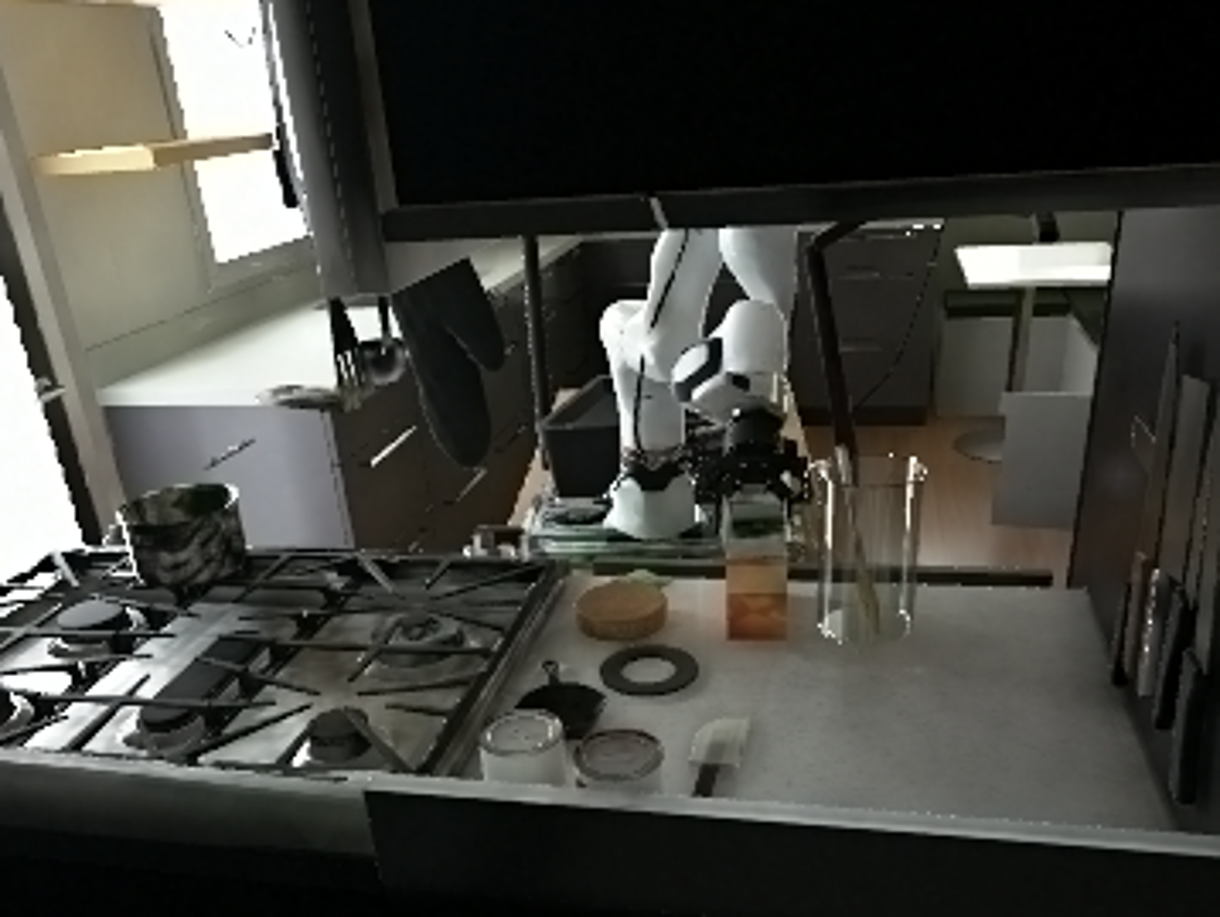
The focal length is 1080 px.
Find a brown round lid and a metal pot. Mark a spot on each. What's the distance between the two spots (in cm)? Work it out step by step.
Brown round lid: at (604, 622), depth ≈ 131.2 cm
Metal pot: at (158, 540), depth ≈ 141.5 cm
Offset across the image ≈ 59.3 cm
Depth offset = 141.5 − 131.2 = 10.3 cm
Straight-line distance = √(offset across the image² + depth offset²) = √(59.3² + 10.3²) = 60.2 cm
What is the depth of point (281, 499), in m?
2.723
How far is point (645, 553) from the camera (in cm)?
190.1
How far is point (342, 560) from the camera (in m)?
1.494
